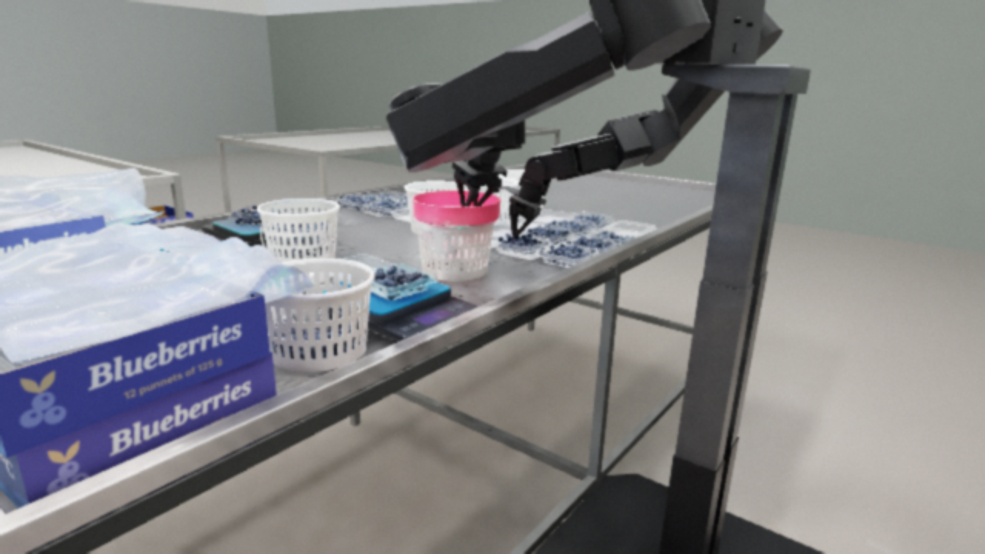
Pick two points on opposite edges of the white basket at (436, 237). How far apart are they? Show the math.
Physical size ≈ 14.7 cm
Opposite edges: (420, 249), (489, 252)
Apparent size = √((489 − 420)² + (252 − 249)²) = 69 px
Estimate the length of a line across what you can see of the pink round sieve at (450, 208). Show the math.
Physical size ≈ 18.3 cm
Opposite edges: (412, 208), (500, 208)
Apparent size = 500 − 412 = 88 px
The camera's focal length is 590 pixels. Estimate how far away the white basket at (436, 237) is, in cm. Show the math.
Depth = focal length × physical size / apparent size = 590 × 14.7 / 69 = 125.7 cm
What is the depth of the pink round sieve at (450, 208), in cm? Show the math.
Depth = focal length × physical size / apparent size = 590 × 18.3 / 88 = 122.7 cm
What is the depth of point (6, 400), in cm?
51.9
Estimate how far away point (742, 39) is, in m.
0.956
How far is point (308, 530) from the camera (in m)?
1.735
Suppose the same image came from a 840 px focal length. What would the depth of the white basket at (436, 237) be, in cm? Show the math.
Depth = focal length × physical size / apparent size = 840 × 14.7 / 69 = 179.0 cm
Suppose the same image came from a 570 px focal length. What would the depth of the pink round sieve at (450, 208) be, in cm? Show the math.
Depth = focal length × physical size / apparent size = 570 × 18.3 / 88 = 118.5 cm
